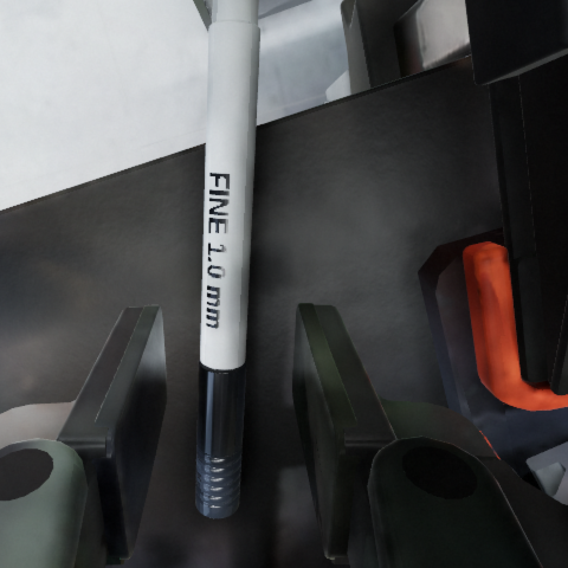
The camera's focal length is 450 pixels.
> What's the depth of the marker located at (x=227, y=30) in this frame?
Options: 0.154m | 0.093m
0.093m
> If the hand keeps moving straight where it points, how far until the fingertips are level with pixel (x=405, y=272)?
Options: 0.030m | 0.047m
0.030m
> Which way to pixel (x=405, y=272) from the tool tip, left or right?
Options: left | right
right
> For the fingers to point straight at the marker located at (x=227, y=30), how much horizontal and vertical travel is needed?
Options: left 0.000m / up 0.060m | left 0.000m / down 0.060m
left 0.000m / up 0.060m
